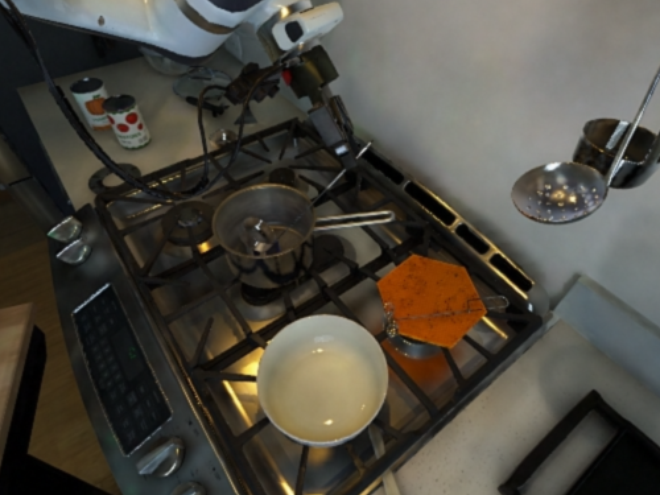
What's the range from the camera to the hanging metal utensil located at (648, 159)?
33.0cm
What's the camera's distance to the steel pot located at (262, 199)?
74.7cm
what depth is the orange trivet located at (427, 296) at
68.6cm
